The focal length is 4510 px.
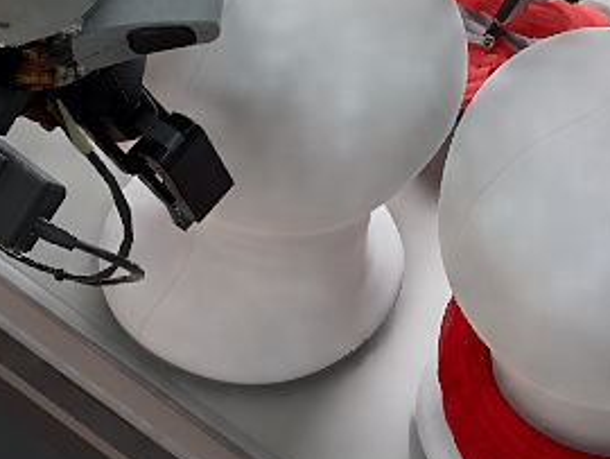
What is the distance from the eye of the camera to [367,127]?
2197 millimetres

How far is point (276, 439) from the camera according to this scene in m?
2.364

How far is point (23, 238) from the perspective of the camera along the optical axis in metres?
2.044

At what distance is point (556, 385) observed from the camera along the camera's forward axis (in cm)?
219.5

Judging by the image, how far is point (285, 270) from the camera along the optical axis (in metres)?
2.338

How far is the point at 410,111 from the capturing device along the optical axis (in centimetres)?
220.6

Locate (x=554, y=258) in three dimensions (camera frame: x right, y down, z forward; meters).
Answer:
(0.118, 0.014, 2.131)

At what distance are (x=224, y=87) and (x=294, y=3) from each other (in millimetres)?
54

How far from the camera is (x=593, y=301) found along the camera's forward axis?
2128 mm

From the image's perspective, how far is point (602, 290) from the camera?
212.4 centimetres

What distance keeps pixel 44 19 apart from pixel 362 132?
240 millimetres

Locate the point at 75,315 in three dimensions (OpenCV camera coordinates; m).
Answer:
(-0.123, 0.046, 2.412)

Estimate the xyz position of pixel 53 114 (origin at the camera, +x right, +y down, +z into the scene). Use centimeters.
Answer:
(-11.6, -5.3, 207.8)

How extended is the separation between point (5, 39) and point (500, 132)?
27.1 centimetres

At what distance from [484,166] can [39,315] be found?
14.08 inches

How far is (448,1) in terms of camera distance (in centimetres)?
223.5
